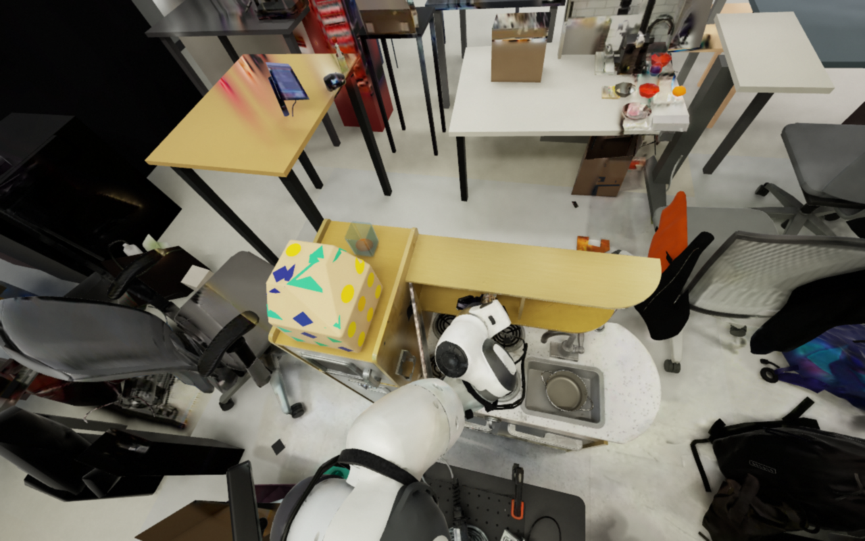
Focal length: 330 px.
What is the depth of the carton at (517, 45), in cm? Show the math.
Actual size ≈ 28.0 cm
Opposite edges: (491, 45), (545, 47)
Size in pixels = √((545 - 491)² + (47 - 45)²) = 54 px
Distance from the camera = focal length × actual size / size in pixels = 330 × 28.0 / 54 = 171.1 cm
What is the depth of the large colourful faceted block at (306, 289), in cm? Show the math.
Actual size ≈ 24.0 cm
Opposite edges: (269, 277), (374, 313)
Size in pixels = √((374 - 269)² + (313 - 277)²) = 111 px
Distance from the camera = focal length × actual size / size in pixels = 330 × 24.0 / 111 = 71.4 cm
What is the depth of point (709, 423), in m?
1.465
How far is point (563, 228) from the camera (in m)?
2.083
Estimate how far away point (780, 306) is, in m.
1.176
